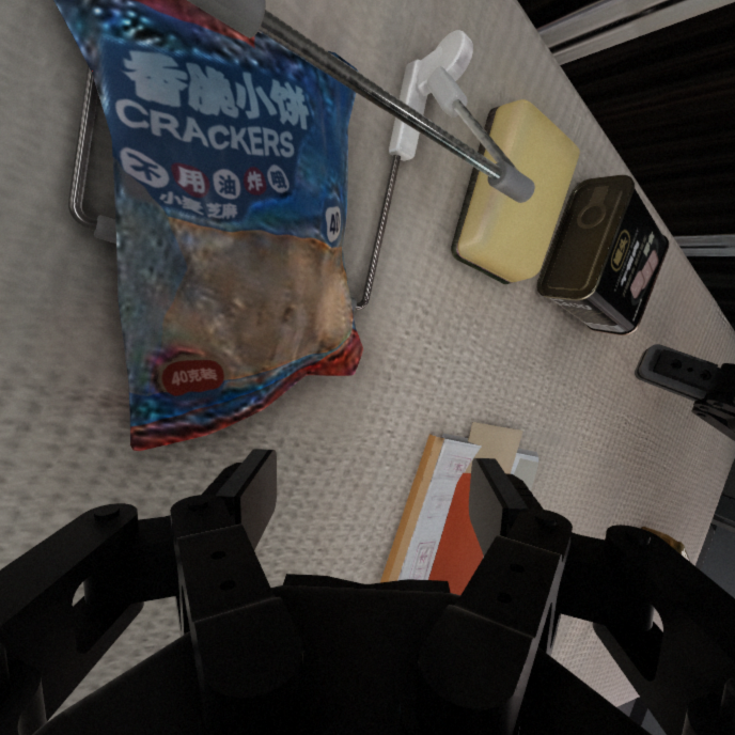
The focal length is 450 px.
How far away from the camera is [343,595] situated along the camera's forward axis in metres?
0.08

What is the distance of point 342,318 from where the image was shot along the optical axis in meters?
0.23

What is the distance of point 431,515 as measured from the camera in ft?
1.09

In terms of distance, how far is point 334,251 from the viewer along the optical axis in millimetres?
215

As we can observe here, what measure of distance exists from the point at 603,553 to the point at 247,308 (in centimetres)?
15.3

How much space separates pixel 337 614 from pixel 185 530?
4.1 cm

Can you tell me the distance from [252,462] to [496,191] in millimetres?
220

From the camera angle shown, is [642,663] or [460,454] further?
[460,454]

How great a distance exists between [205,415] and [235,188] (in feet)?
0.31

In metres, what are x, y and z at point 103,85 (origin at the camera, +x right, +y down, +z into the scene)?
(-0.093, -0.098, 0.160)

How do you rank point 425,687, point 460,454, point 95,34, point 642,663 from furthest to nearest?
point 460,454
point 95,34
point 642,663
point 425,687

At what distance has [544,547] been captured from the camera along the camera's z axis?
9.3 centimetres

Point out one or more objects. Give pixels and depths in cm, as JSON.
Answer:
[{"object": "notebook", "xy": [438, 467], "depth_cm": 32.6}, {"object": "black container", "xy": [605, 253], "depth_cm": 31.7}]

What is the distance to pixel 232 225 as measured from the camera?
17.4cm

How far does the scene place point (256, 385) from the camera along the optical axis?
21.0 centimetres

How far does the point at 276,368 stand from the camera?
213mm

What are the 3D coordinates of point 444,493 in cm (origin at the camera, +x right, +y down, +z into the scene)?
(5.8, 9.5, 33.6)

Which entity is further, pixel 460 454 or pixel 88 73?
pixel 460 454
